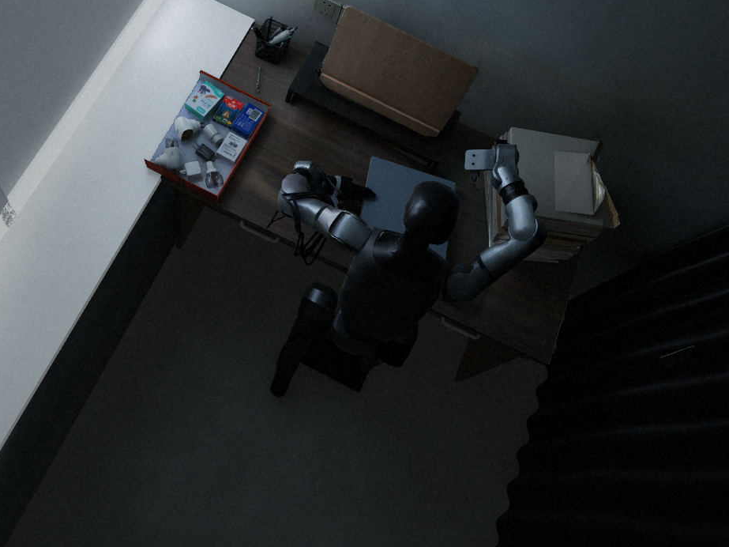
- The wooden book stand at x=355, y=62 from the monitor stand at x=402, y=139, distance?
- 0.25 metres.
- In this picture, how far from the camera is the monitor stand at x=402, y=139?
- 2.04 metres.
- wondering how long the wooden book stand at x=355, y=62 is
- 0.37 metres.
